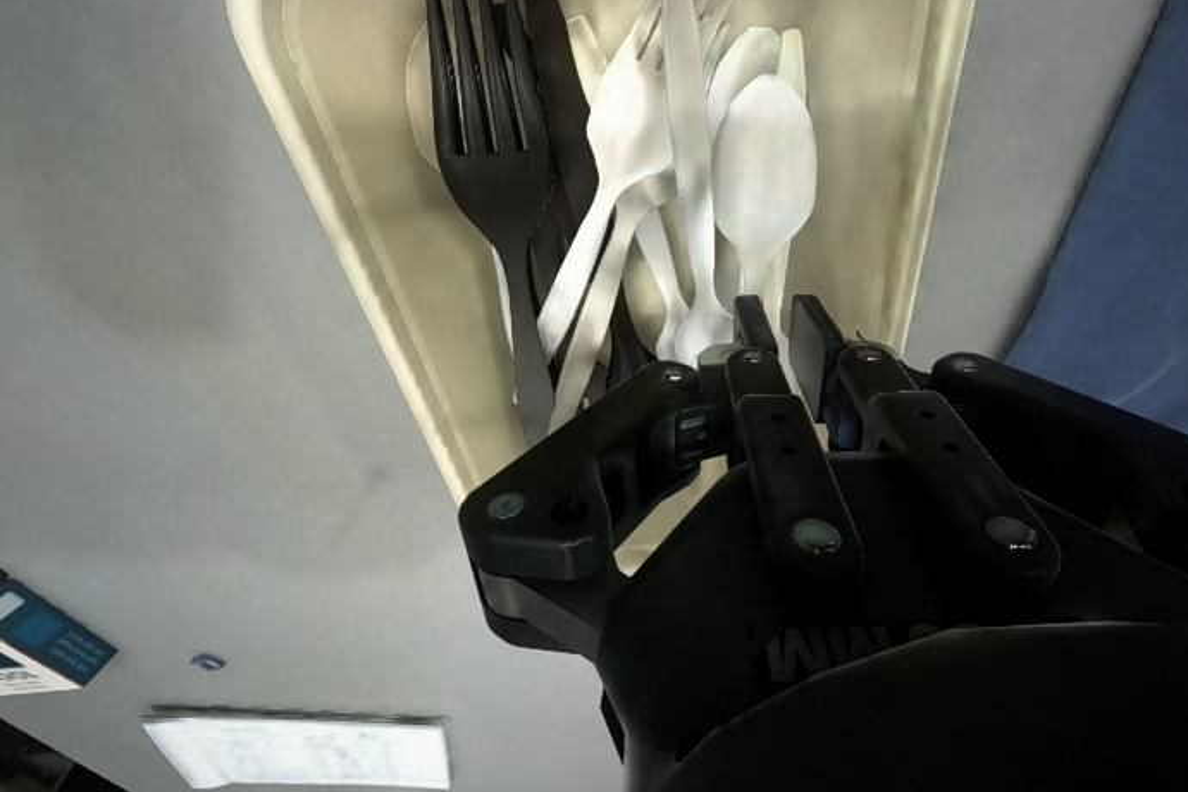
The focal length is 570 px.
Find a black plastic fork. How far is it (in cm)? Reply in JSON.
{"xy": [512, 210], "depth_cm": 16.1}
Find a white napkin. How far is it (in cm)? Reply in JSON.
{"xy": [195, 751], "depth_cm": 45.1}
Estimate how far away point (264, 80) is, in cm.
12.2
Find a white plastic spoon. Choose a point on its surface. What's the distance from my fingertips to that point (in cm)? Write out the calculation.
Where the fingertips would meet: at (773, 326), depth ≈ 17.1 cm
White plastic spoon: at (756, 123), depth ≈ 16.0 cm
Ahead = object depth - fingertip depth = 16.0 - 17.1 = -1.1 cm
Right of the fingertips ≈ -0.6 cm
Down from the fingertips ≈ -5.6 cm
Total distance = √(ahead² + right² + down²) = √((-1.1)² + (-0.6)² + (-5.6)²) = 5.7 cm
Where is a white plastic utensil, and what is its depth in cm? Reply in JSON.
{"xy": [651, 190], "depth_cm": 17.4}
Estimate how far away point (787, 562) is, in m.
0.072
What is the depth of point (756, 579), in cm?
7.7
